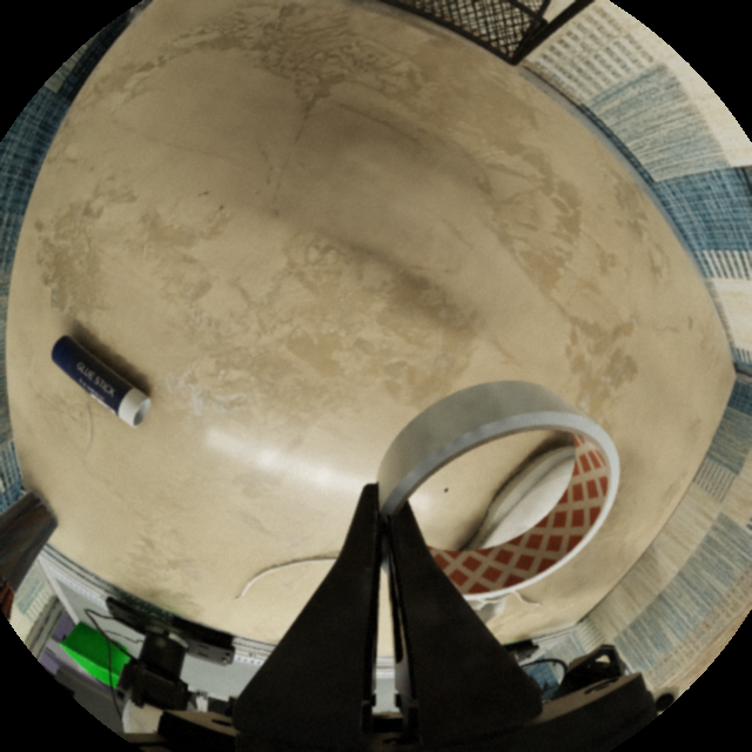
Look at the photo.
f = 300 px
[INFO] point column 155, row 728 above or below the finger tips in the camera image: below
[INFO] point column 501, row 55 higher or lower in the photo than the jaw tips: higher
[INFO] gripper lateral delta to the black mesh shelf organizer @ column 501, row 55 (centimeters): right: 6.1
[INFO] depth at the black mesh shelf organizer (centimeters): 8.2
